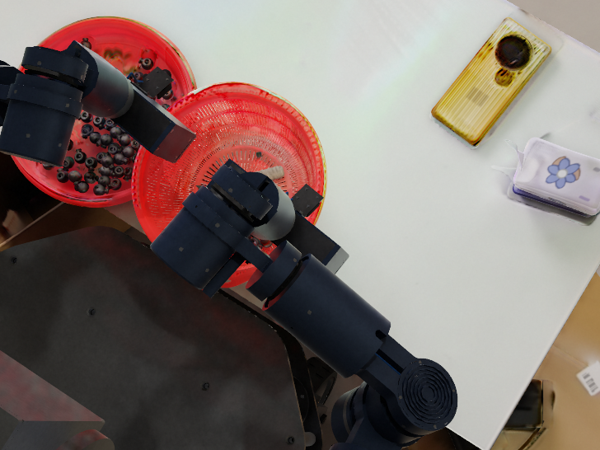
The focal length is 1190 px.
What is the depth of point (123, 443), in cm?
161.8
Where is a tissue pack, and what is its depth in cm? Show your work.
Position in the image: (538, 161)
Edge pixels: (542, 202), (561, 146)
Apparent size = √((561 - 542)² + (202 - 146)²) = 59 px
True size ≈ 7.7 cm
Distance = focal length × true size / apparent size = 1190 × 7.7 / 59 = 155.3 cm
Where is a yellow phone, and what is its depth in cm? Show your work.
Position in the image: (469, 96)
Edge pixels: (452, 130), (530, 32)
Apparent size = √((530 - 452)² + (130 - 32)²) = 125 px
True size ≈ 16.4 cm
Distance = focal length × true size / apparent size = 1190 × 16.4 / 125 = 156.1 cm
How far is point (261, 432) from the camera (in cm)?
159.8
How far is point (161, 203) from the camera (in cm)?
151.1
